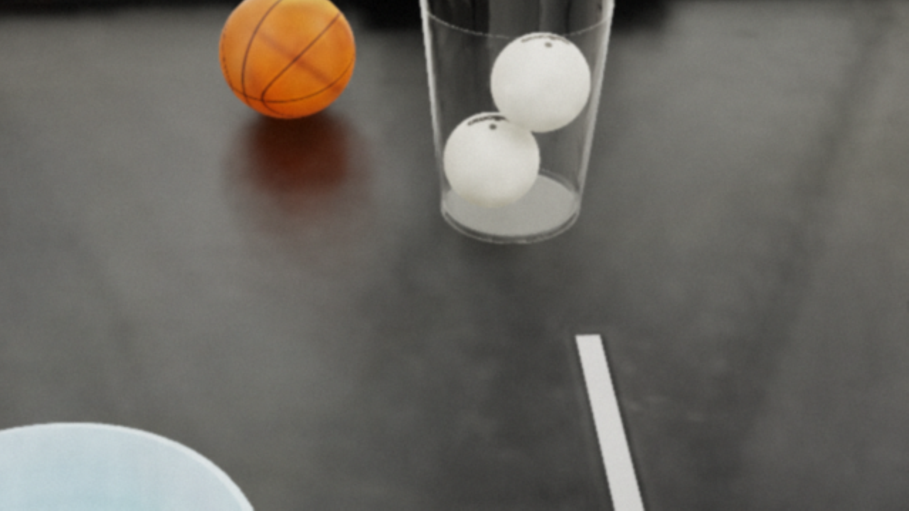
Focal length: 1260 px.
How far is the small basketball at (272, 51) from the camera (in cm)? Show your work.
Actual span ≈ 6.3 cm
Opposite edges: (219, 51), (355, 51)
Span in the image = 355 - 219 = 136 px
Depth = focal length * actual span / span in the image = 1260 * 6.3 / 136 = 58.4 cm
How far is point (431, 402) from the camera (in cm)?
42.9
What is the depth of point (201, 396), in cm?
43.5
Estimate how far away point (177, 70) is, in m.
0.655
